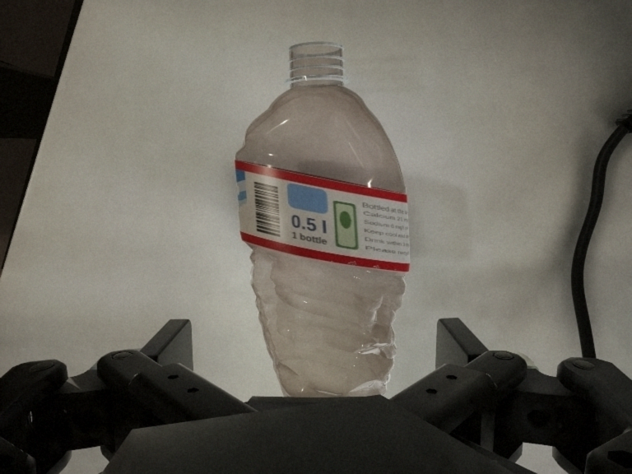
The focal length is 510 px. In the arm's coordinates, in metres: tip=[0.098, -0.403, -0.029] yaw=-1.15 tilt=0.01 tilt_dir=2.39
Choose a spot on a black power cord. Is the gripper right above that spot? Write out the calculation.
Black power cord: pixel (578, 269)
Going straight down, the gripper lands at: (314, 303)
Gap right in the picture ≈ 0.137 m
Gap up in the picture ≈ 0.007 m
Picture right, in the arm's axes = (cos(yaw), sin(yaw)) = (cos(-1.15), sin(-1.15)) = (0.408, -0.913)
Picture up, in the arm's axes = (-sin(yaw), cos(yaw)) = (0.913, 0.408)
Move = gap right * picture right + gap up * picture up = 0.137 * (0.408, -0.913) + 0.007 * (0.913, 0.408) = (0.062, -0.122) m
New position = tip + move = (0.098, -0.403) + (0.062, -0.122) = (0.160, -0.525) m
Length of the move = sqrt(0.062^2 + (-0.122)^2) = 0.137 m
Lined up (within 0.02 m)? 0.137 >= 0.02, so no
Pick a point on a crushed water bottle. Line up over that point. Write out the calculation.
Crushed water bottle: pixel (332, 216)
Going straight down, the gripper lands at: (314, 303)
Gap right in the picture ≈ 0.008 m
Gap up in the picture ≈ 0.039 m
Picture right, in the arm's axes = (cos(yaw), sin(yaw)) = (cos(-1.15), sin(-1.15)) = (0.408, -0.913)
Picture up, in the arm's axes = (-sin(yaw), cos(yaw)) = (0.913, 0.408)
Move = gap right * picture right + gap up * picture up = 0.008 * (0.408, -0.913) + 0.039 * (0.913, 0.408) = (0.039, 0.009) m
New position = tip + move = (0.098, -0.403) + (0.039, 0.009) = (0.137, -0.394) m
Length of the move = sqrt(0.039^2 + 0.009^2) = 0.040 m
Lined up to begin with (within 0.02 m)? 0.040 >= 0.02, so no
